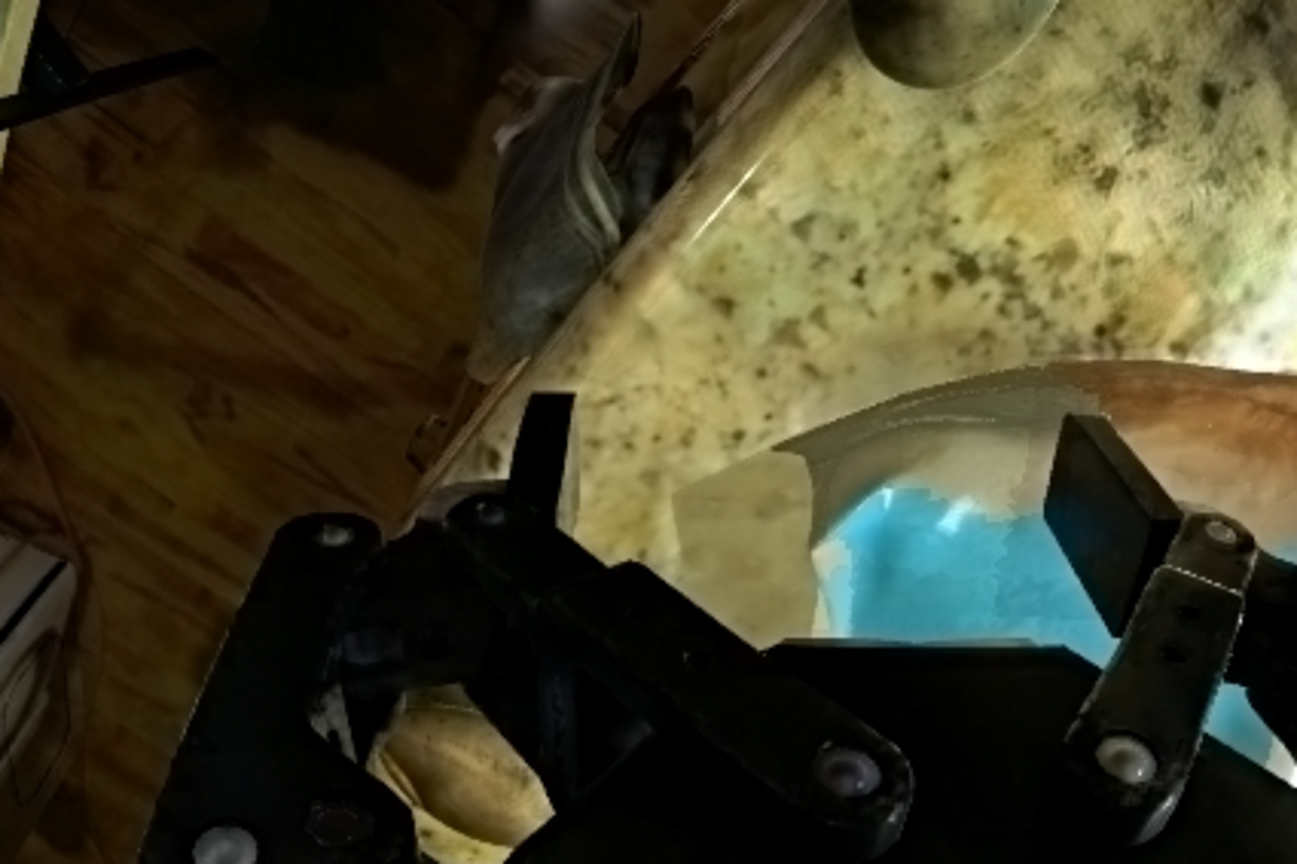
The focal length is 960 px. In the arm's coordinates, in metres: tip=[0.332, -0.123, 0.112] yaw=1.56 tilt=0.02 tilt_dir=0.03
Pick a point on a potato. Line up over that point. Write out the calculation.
Potato: pixel (947, 10)
Going straight down, the gripper lands at: (761, 253)
Error right in the picture ≈ 0.034 m
Error up in the picture ≈ 0.074 m
Picture right, in the arm's axes = (cos(yaw), sin(yaw)) = (cos(1.56), sin(1.56)) = (0.011, 1.000)
Picture up, in the arm's axes = (-sin(yaw), cos(yaw)) = (-1.000, 0.011)
Move = error right × picture right + error up × picture up = 0.034 × (0.011, 1.000) + 0.074 × (-1.000, 0.011) = (-0.074, 0.035) m
New position = tip + move = (0.332, -0.123) + (-0.074, 0.035) = (0.258, -0.088) m
Length of the move = √((-0.074)² + 0.035²) = 0.082 m
Lined up before moving (within 0.02 m)? 0.082 ≥ 0.02, so no
